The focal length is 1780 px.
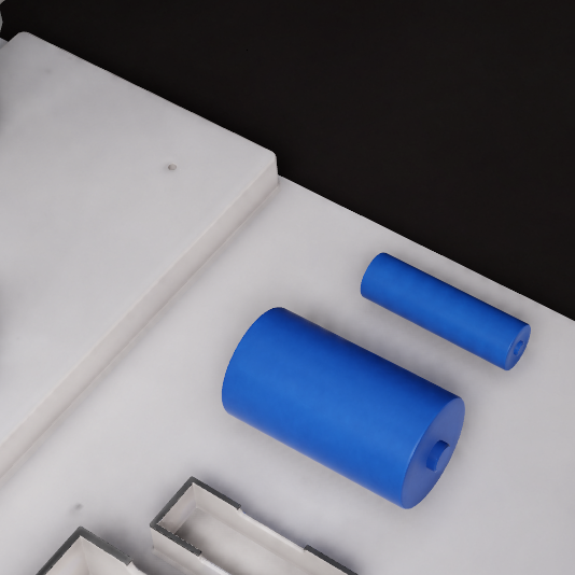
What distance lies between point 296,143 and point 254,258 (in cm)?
5.6

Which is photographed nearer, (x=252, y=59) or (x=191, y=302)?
(x=191, y=302)

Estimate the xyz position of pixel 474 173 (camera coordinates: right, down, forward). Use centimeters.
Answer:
(5.9, -3.6, 56.6)

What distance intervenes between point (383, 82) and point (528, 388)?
0.450ft

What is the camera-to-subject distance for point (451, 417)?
472 mm

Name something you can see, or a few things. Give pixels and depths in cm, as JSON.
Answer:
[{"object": "large blue battery", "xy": [358, 391], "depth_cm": 46.7}, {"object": "thin blue battery", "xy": [416, 292], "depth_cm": 51.1}]

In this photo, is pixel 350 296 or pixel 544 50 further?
pixel 544 50

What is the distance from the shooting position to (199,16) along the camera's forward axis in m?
0.62

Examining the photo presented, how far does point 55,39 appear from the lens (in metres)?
0.62

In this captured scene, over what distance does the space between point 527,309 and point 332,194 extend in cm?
7.8

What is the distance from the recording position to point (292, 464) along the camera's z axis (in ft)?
1.61

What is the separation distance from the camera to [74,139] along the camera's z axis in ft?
1.83

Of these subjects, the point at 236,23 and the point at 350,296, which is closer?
the point at 350,296

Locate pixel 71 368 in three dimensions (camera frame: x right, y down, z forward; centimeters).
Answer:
(-6.1, 2.3, 50.0)

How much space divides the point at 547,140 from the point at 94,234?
151 millimetres

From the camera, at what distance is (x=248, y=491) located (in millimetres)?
487

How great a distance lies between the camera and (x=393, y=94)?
0.59 metres

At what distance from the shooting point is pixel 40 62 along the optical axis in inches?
22.83
